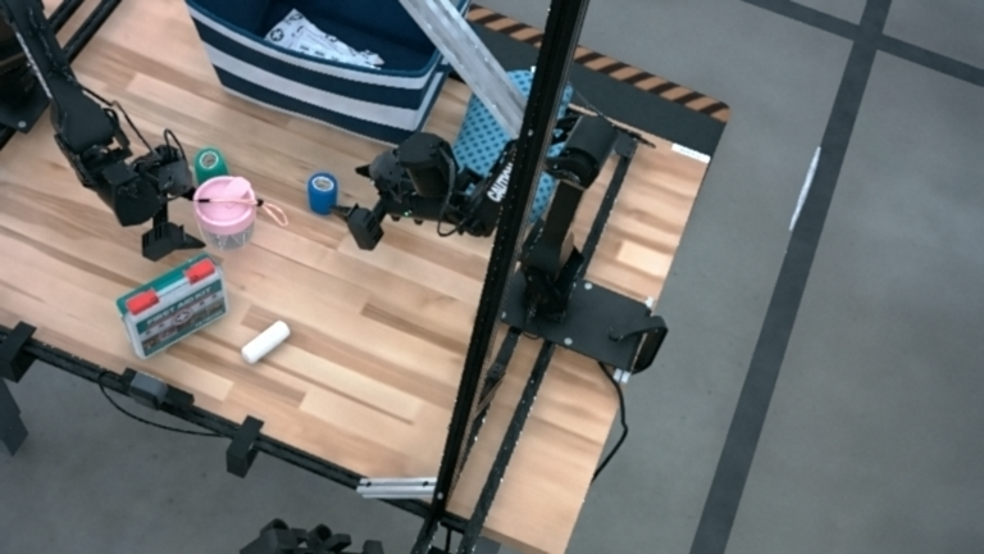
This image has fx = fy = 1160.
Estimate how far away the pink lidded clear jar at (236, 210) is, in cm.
174.8
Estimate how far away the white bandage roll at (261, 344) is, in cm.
166.3
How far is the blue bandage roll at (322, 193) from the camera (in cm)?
182.3
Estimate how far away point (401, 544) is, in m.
2.425
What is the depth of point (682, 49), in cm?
325.9
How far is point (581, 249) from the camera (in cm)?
185.5
